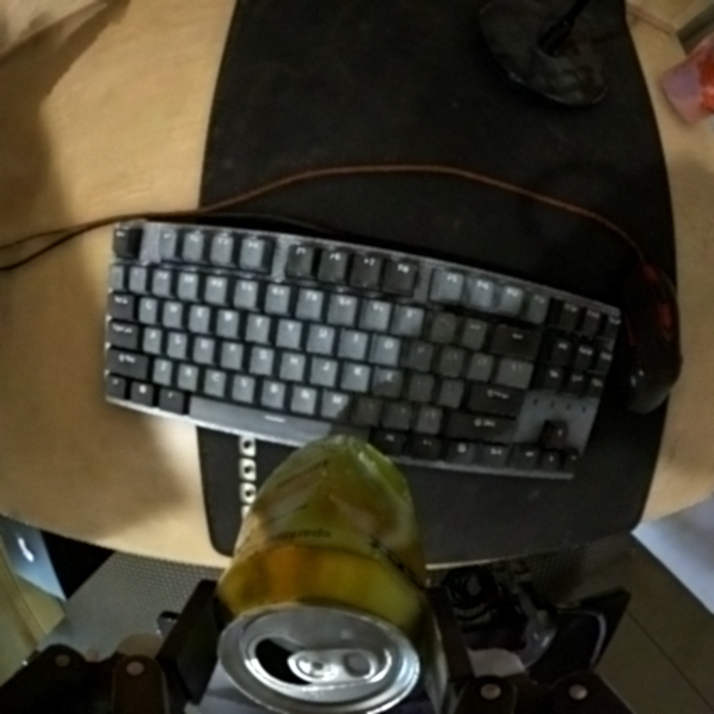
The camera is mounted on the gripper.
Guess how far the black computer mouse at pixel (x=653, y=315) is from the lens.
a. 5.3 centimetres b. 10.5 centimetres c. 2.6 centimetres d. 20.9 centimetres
d
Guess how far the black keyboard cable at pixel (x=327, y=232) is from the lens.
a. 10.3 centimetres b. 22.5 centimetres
b
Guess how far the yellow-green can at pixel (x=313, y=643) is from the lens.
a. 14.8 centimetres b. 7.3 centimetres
b
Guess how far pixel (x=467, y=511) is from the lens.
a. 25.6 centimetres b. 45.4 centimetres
a
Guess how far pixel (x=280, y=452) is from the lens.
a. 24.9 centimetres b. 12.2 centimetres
a
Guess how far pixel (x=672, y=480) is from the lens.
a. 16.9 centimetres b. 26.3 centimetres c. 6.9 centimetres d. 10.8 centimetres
b
